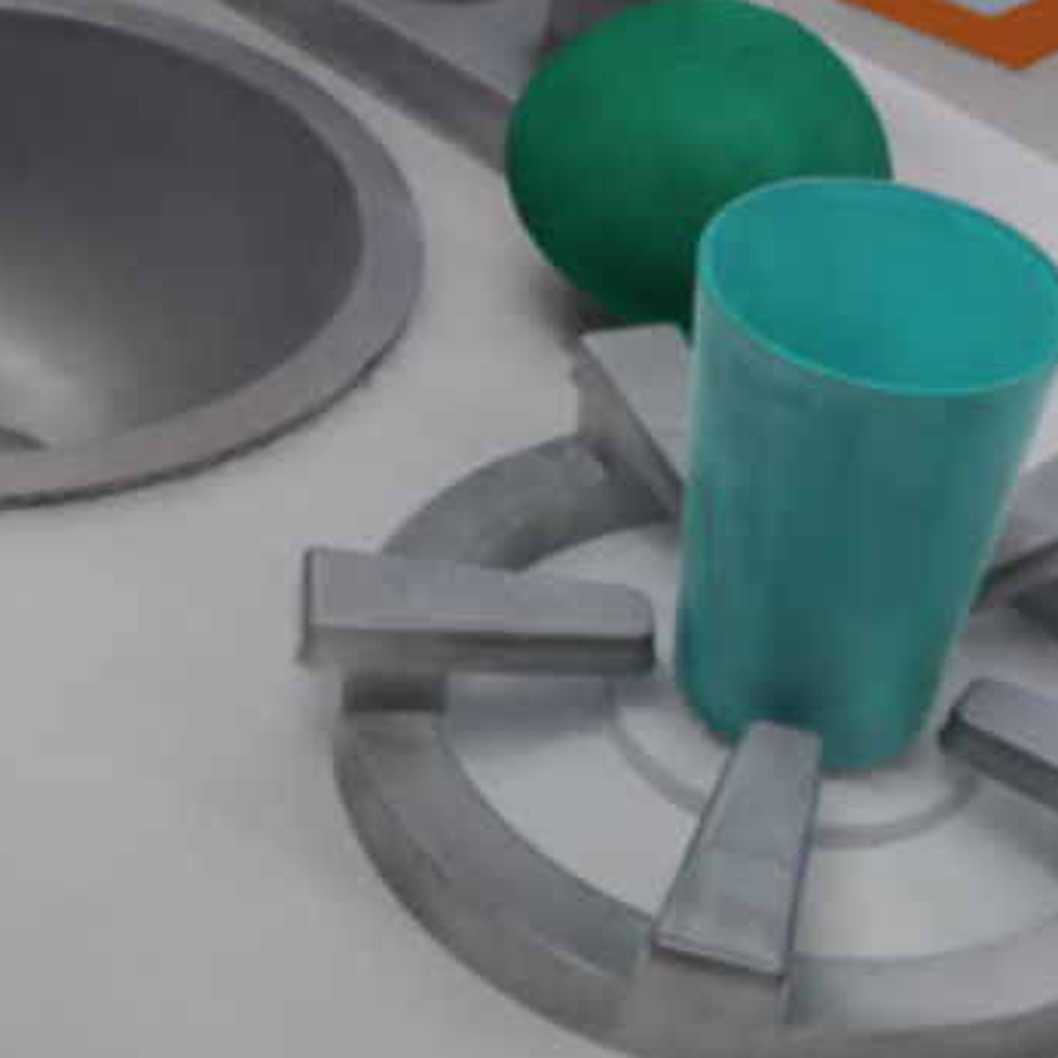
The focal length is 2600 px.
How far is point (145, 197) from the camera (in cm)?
50.6
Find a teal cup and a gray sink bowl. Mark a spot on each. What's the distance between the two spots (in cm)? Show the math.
Teal cup: at (885, 527), depth ≈ 32.5 cm
Gray sink bowl: at (10, 261), depth ≈ 50.9 cm
Gap in the image plane ≈ 17.9 cm
Depth gap = 50.9 - 32.5 = 18.4 cm
Total distance = √(gap in the image plane² + depth gap²) = √(17.9² + 18.4²) = 25.7 cm
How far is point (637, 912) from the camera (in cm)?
33.3
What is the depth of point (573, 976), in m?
0.33
